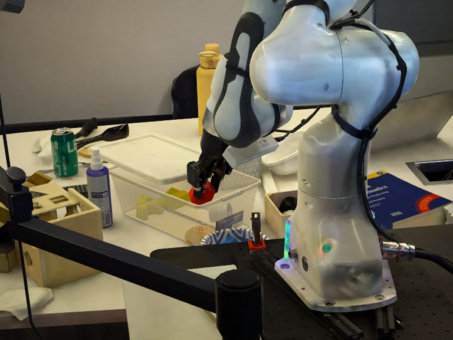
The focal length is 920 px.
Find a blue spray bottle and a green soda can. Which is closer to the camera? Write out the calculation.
Blue spray bottle: at (94, 175), depth ~ 205.9 cm
Green soda can: at (68, 159), depth ~ 238.2 cm
Depths: 205.9 < 238.2
Answer: blue spray bottle
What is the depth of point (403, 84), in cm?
132.6
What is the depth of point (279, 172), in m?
2.325
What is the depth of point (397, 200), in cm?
210.2
